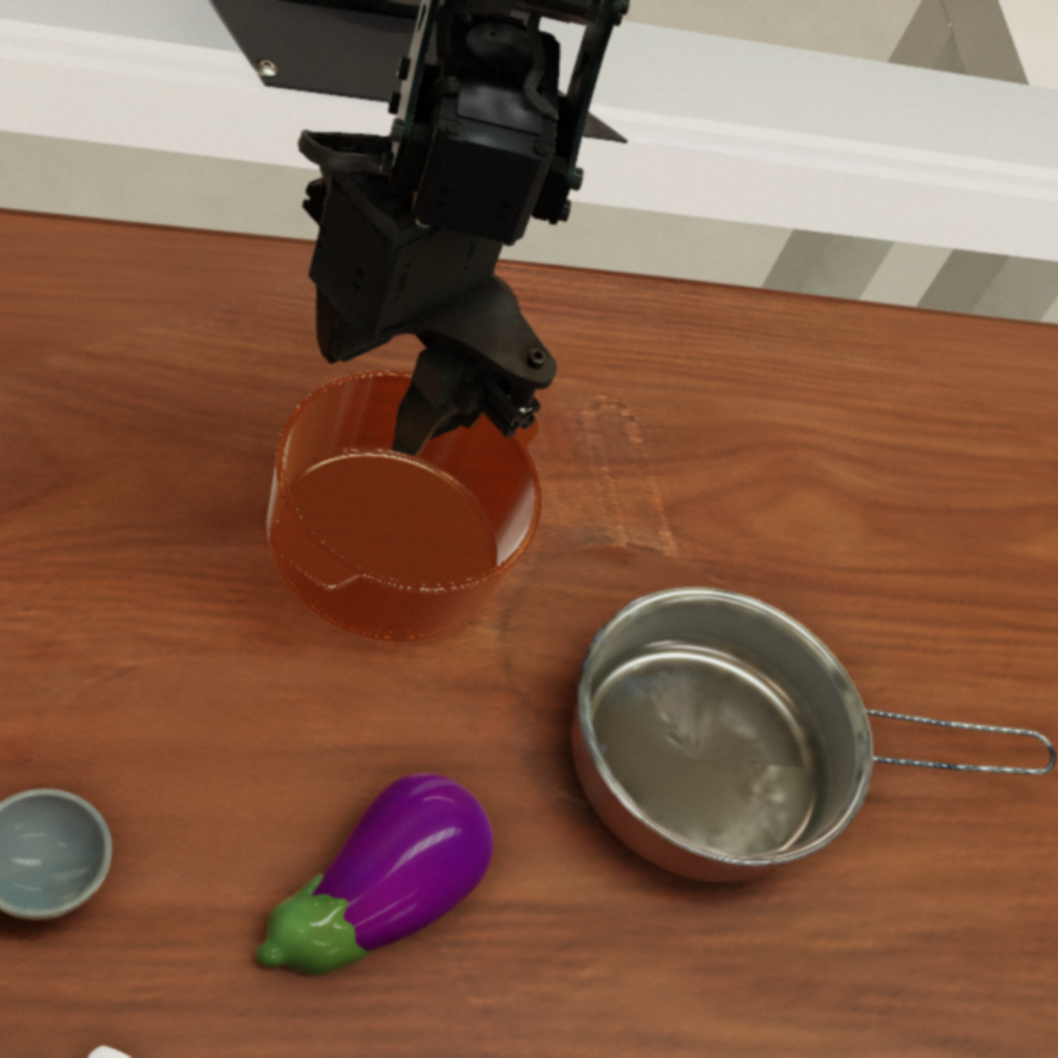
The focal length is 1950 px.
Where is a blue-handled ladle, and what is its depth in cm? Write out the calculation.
Position in the image: (14, 863)
Edges: (13, 795), (22, 918)
Size in the image = √((22 - 13)² + (918 - 795)²) = 123 px
Actual size ≈ 3.5 cm
Distance = focal length × actual size / size in the image = 1950 × 3.5 / 123 = 55.5 cm
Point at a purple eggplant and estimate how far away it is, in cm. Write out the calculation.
Position in the image: (389, 903)
Edges: (297, 970), (473, 794)
Size in the image = √((473 - 297)² + (970 - 794)²) = 249 px
Actual size ≈ 7.2 cm
Distance = focal length × actual size / size in the image = 1950 × 7.2 / 249 = 56.4 cm
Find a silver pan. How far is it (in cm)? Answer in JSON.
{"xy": [689, 714], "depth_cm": 64.5}
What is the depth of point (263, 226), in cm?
164.1
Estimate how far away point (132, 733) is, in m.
0.58
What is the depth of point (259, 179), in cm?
166.9
